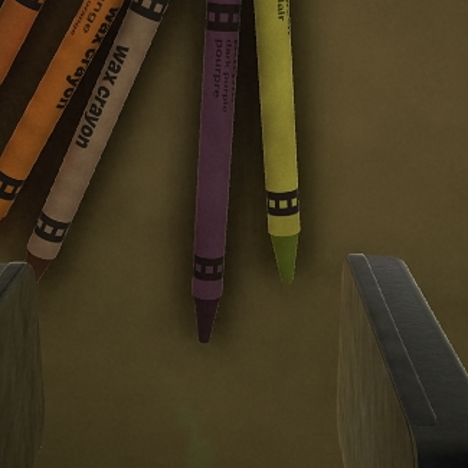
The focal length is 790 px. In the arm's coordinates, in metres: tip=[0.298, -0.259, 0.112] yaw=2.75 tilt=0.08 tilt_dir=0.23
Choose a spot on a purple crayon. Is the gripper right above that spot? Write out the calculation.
Purple crayon: pixel (210, 239)
Going straight down, the gripper lands at: (243, 122)
Gap right in the image ≈ -0.007 m
Gap up in the image ≈ -0.027 m
Image right, in the arm's axes = (cos(yaw), sin(yaw)) = (cos(2.75), sin(2.75)) = (-0.924, 0.382)
Image up, in the arm's axes = (-sin(yaw), cos(yaw)) = (-0.382, -0.924)
Move = gap right × image right + gap up × image up = -0.007 × (-0.924, 0.382) + (-0.027) × (-0.382, -0.924) = (0.017, 0.022) m
Target = tip + move = (0.298, -0.259) + (0.017, 0.022) = (0.315, -0.237) m
Distance to move = √(0.017² + 0.022²) = 0.028 m
Lined up (within 0.02 m)? 0.028 ≥ 0.02, so no
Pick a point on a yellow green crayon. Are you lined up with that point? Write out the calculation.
Yellow green crayon: pixel (272, 46)
Going straight down, the gripper lands at: (243, 122)
Gap right in the image ≈ 0.007 m
Gap up in the image ≈ 0.019 m
Image right, in the arm's axes = (cos(yaw), sin(yaw)) = (cos(2.75), sin(2.75)) = (-0.924, 0.382)
Image up, in the arm's axes = (-sin(yaw), cos(yaw)) = (-0.382, -0.924)
Move = gap right × image right + gap up × image up = 0.007 × (-0.924, 0.382) + 0.019 × (-0.382, -0.924) = (-0.014, -0.015) m
Target = tip + move = (0.298, -0.259) + (-0.014, -0.015) = (0.284, -0.274) m
Distance to move = √((-0.014)² + (-0.015)²) = 0.021 m
Lined up (within 0.02 m)? 0.021 ≥ 0.02, so no
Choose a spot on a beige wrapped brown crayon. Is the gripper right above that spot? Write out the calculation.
Beige wrapped brown crayon: pixel (84, 147)
Going straight down, the gripper lands at: (243, 122)
Gap right in the image ≈ -0.037 m
Gap up in the image ≈ -0.004 m
Image right, in the arm's axes = (cos(yaw), sin(yaw)) = (cos(2.75), sin(2.75)) = (-0.924, 0.382)
Image up, in the arm's axes = (-sin(yaw), cos(yaw)) = (-0.382, -0.924)
Move = gap right × image right + gap up × image up = -0.037 × (-0.924, 0.382) + (-0.004) × (-0.382, -0.924) = (0.036, -0.010) m
Target = tip + move = (0.298, -0.259) + (0.036, -0.010) = (0.334, -0.269) m
Distance to move = √(0.036² + (-0.010)²) = 0.037 m
Lined up (within 0.02 m)? 0.037 ≥ 0.02, so no
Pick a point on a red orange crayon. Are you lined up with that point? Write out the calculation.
Red orange crayon: pixel (16, 16)
Going straight down, the gripper lands at: (243, 122)
Gap right in the image ≈ -0.051 m
Gap up in the image ≈ 0.027 m
Image right, in the arm's axes = (cos(yaw), sin(yaw)) = (cos(2.75), sin(2.75)) = (-0.924, 0.382)
Image up, in the arm's axes = (-sin(yaw), cos(yaw)) = (-0.382, -0.924)
Move = gap right × image right + gap up × image up = -0.051 × (-0.924, 0.382) + 0.027 × (-0.382, -0.924) = (0.037, -0.044) m
Target = tip + move = (0.298, -0.259) + (0.037, -0.044) = (0.335, -0.303) m
Distance to move = √(0.037² + (-0.044)²) = 0.057 m
Lined up (within 0.02 m)? 0.057 ≥ 0.02, so no
